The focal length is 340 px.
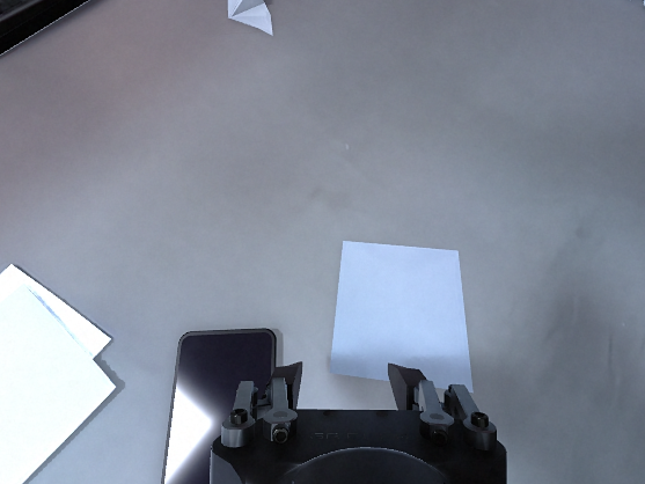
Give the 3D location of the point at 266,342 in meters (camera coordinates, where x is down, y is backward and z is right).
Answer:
(0.072, -0.250, -0.039)

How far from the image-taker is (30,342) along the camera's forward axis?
0.845ft

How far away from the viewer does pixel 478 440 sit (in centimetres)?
10.3

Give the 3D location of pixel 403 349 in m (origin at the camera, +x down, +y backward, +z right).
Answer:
(0.080, -0.252, 0.061)

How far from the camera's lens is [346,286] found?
10.62 inches

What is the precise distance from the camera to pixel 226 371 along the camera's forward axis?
0.244m

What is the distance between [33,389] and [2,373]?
0.026m

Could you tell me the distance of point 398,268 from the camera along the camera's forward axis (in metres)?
0.275

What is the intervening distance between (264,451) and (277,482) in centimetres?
1.5

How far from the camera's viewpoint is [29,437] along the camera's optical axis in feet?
0.775

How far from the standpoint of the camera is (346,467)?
0.252ft

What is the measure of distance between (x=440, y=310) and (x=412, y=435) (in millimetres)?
162

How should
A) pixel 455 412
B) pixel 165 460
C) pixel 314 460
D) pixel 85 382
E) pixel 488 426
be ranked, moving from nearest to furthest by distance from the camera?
pixel 314 460
pixel 488 426
pixel 455 412
pixel 165 460
pixel 85 382

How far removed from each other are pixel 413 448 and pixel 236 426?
5.5cm

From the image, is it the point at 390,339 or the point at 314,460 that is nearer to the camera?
the point at 314,460

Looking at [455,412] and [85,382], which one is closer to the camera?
[455,412]

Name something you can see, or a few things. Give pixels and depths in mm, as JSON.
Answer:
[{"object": "white folded paper", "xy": [240, 1], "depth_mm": 375}]

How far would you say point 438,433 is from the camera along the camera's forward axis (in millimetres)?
105
